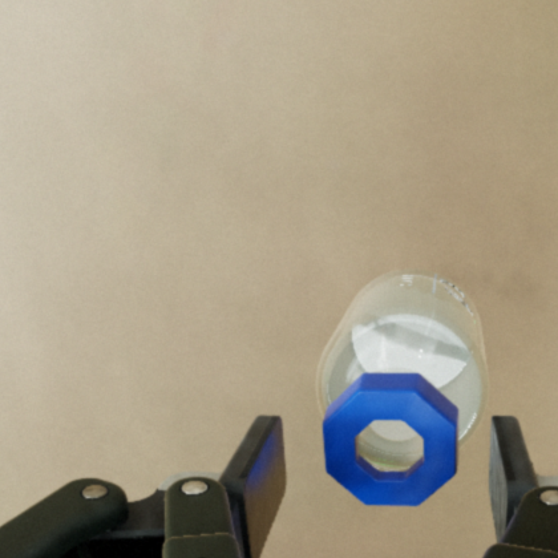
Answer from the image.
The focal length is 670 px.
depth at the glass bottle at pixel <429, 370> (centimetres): 18.8
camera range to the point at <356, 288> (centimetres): 26.9
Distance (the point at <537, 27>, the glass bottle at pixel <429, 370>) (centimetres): 14.1
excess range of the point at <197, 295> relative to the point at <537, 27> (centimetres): 5.4
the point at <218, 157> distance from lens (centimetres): 26.9
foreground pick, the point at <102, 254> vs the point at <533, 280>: point at <533, 280>
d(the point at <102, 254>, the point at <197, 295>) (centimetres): 4.6
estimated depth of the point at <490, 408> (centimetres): 26.8
